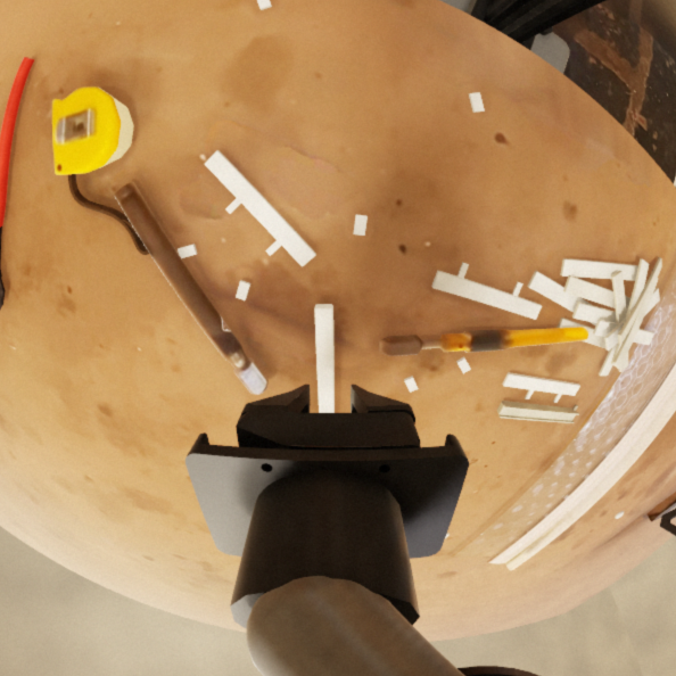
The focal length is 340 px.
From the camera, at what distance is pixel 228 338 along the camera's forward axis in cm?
20.8

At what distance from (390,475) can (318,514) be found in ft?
0.10

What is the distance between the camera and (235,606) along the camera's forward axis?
71 millimetres

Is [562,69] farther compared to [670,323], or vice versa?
[562,69]

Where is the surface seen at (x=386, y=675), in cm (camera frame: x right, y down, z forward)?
(0.9, 6.1, 3.8)

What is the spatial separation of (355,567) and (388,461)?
0.04 metres

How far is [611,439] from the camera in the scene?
28.1cm

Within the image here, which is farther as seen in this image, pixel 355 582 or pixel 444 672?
pixel 355 582

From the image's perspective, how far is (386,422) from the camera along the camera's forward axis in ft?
0.41

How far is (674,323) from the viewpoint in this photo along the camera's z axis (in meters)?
0.21

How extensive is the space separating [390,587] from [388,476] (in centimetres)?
4.2

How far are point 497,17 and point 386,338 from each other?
0.72 meters

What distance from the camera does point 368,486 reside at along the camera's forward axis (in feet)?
0.34

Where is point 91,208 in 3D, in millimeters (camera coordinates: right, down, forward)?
(-163, -84, 168)

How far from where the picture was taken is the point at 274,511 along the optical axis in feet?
0.31

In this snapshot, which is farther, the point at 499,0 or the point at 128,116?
the point at 499,0

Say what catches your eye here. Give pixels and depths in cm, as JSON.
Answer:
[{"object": "brown rod", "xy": [223, 335], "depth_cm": 20.5}, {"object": "white tabbed strip", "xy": [507, 304], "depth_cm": 20.6}, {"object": "white plastic strip", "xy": [324, 328], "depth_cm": 20.9}, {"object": "translucent patterned sheet", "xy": [675, 315], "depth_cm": 20.8}, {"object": "cream moulding strip", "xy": [665, 397], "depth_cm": 25.0}, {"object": "yellow tape measure", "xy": [76, 129], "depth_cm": 12.6}]

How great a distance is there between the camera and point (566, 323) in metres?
0.21
